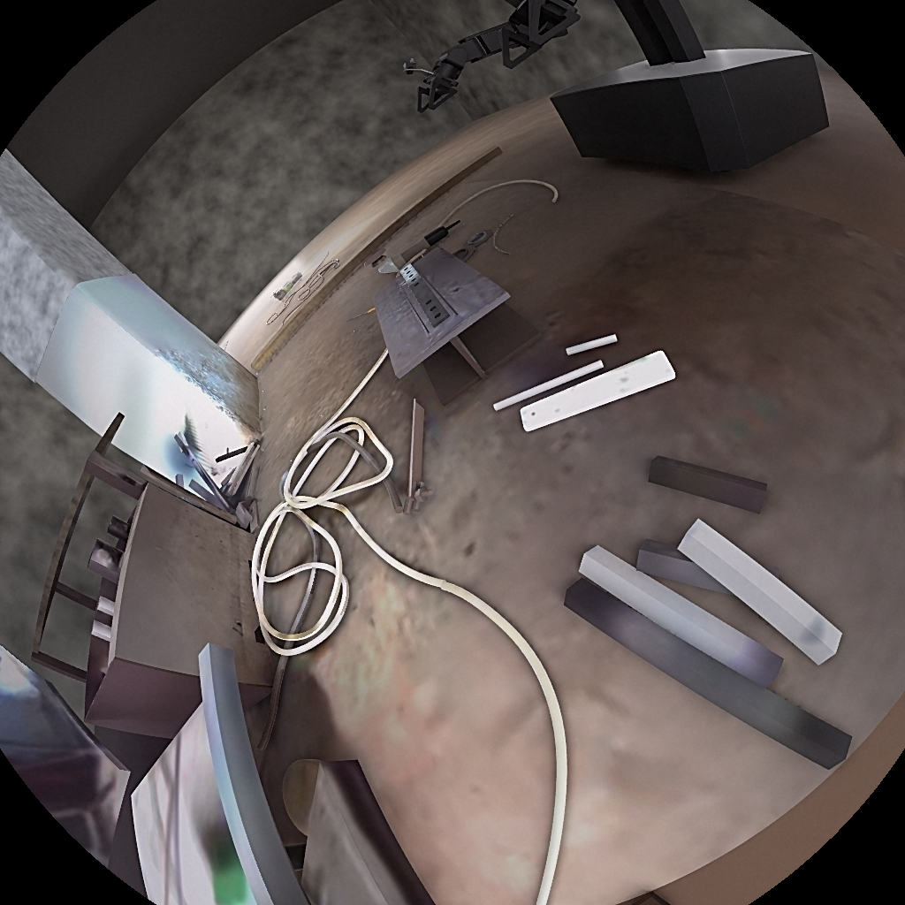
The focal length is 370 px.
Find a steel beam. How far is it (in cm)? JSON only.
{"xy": [452, 350], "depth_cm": 65.0}
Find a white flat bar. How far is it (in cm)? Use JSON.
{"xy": [615, 388], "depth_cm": 41.4}
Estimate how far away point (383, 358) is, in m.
0.799
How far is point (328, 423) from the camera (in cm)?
78.1
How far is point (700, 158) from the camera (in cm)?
45.6
